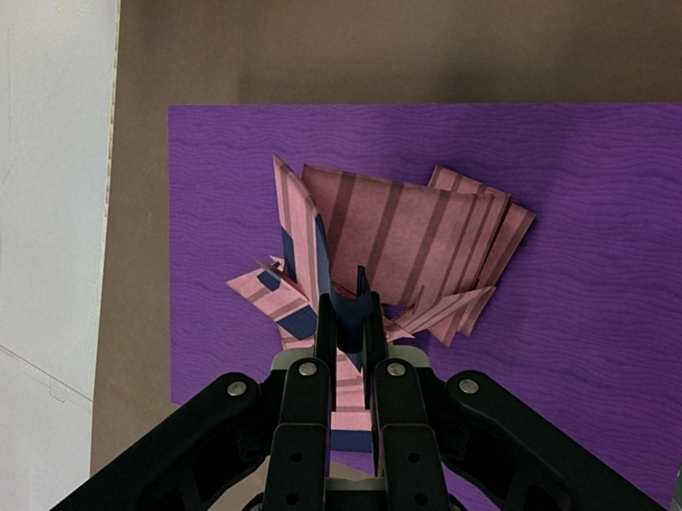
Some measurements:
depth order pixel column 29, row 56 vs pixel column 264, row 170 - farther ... Pixel column 29, row 56.
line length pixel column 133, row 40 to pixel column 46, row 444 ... 77.5 cm.
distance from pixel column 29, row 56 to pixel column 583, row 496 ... 93.8 cm.
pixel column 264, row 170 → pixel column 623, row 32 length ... 34.8 cm.
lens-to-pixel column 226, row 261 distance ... 49.6 cm.
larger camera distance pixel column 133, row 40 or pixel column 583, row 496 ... Pixel column 133, row 40.
